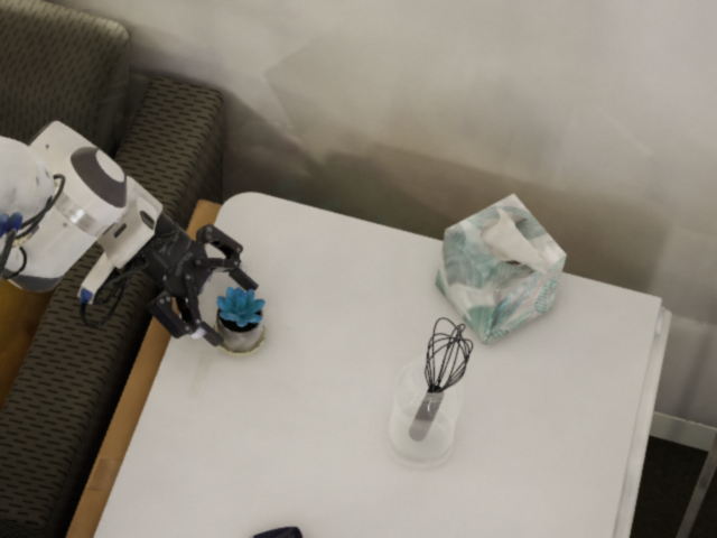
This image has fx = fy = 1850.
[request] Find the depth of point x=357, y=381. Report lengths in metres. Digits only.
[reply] 2.38
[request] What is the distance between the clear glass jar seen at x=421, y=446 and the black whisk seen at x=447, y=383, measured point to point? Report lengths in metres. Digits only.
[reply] 0.11
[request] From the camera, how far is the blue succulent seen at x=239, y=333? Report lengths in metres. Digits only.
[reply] 2.34
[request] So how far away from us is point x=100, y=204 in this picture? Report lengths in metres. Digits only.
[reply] 2.17
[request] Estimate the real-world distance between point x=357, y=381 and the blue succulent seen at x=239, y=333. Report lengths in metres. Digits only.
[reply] 0.17
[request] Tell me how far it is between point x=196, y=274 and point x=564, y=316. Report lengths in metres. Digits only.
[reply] 0.49
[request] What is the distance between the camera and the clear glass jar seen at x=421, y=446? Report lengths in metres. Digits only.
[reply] 2.26
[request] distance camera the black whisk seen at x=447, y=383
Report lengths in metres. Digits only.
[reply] 2.20
